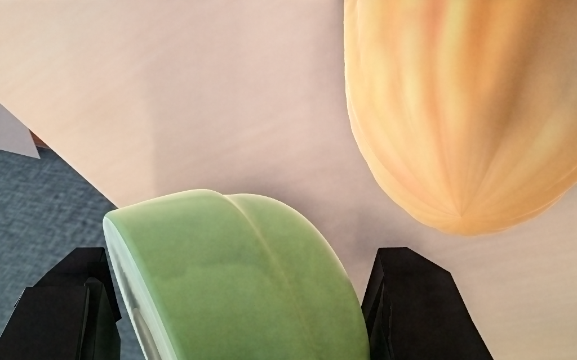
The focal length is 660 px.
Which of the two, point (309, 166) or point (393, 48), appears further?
point (309, 166)

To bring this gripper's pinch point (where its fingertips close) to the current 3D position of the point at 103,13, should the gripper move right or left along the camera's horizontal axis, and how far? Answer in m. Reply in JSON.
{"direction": "left", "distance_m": 0.021}

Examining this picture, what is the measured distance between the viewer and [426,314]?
10.1 centimetres

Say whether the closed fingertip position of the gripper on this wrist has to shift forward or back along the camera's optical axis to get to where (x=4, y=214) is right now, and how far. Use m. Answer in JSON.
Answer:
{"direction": "forward", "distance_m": 0.168}

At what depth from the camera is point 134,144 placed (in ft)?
0.407

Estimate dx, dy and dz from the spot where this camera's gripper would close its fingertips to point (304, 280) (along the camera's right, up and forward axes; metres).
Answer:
(0.010, 0.002, -0.027)

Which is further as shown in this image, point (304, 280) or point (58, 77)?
point (58, 77)

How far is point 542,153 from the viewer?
0.060m

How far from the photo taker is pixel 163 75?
0.361 ft

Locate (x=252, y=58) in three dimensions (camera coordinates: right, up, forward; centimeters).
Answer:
(-0.6, 1.9, 10.3)

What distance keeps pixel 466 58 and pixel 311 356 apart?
0.044m

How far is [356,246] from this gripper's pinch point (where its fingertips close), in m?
0.023

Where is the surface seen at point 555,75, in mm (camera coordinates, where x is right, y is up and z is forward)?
(24, 10, 60)

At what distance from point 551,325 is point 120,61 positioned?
0.094 m

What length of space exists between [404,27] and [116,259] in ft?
0.219

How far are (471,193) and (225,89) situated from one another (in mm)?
58

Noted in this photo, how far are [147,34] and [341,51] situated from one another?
0.031 metres

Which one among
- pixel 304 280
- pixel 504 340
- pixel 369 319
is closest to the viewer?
pixel 304 280

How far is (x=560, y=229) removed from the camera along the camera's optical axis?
111mm

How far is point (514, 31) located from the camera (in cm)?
6.1

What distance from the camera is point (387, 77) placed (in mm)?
66

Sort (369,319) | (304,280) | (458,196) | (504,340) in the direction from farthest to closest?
(504,340) > (369,319) > (304,280) > (458,196)

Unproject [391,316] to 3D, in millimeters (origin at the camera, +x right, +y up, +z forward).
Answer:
(15, -21, 100)

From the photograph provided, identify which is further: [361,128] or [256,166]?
[256,166]

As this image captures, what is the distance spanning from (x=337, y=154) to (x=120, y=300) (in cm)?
16.9

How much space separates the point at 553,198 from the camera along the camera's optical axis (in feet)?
0.212

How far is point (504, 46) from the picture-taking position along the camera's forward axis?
60 mm
